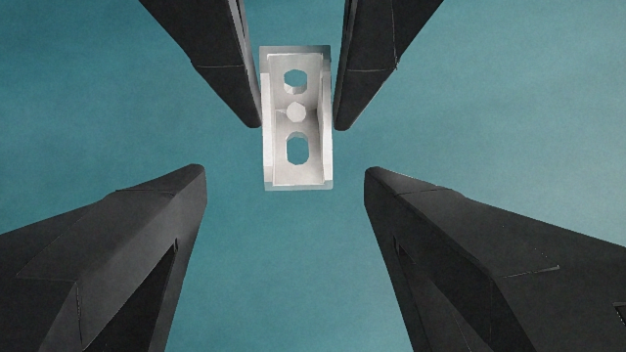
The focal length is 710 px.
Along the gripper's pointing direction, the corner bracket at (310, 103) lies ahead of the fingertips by four centimetres.
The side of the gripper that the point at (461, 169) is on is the right.
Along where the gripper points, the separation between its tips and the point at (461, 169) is eleven centimetres.
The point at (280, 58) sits four centimetres from the gripper's fingertips.
